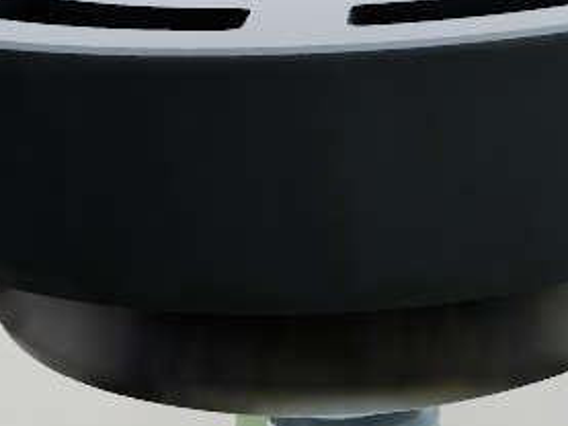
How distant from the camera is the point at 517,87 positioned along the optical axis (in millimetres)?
62

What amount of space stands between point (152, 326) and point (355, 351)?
0.41 inches

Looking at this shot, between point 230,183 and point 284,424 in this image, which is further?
point 284,424

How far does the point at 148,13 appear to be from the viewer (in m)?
0.071

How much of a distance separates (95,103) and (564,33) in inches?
0.81

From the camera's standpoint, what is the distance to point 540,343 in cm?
7.5

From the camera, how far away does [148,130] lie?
0.063 metres

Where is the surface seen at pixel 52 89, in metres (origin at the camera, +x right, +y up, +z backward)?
(-0.010, 0.005, -0.064)

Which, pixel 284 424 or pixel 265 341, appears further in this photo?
pixel 284 424

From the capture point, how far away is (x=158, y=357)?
2.96 inches

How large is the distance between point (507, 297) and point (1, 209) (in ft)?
0.082

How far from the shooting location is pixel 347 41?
2.42 inches

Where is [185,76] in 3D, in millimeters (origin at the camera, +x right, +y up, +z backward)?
(-4, 6, -62)

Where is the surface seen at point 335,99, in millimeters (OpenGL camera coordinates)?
(2, 5, -61)

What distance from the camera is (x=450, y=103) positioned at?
0.062 m

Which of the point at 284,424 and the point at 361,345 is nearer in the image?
the point at 361,345

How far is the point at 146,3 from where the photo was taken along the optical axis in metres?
0.072

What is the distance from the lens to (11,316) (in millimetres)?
83

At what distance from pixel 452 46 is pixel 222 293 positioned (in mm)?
15
